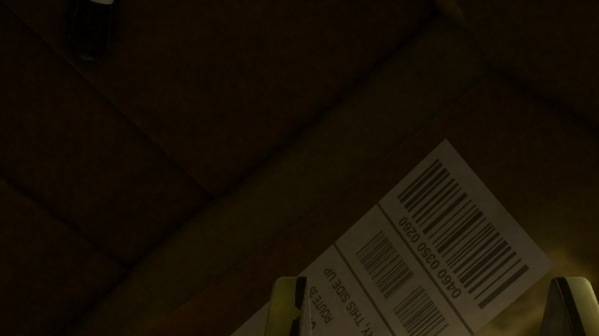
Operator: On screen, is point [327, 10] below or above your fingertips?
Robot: above
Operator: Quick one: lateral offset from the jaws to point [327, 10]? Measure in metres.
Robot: left by 0.034
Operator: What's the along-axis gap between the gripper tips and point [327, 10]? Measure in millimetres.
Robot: 296
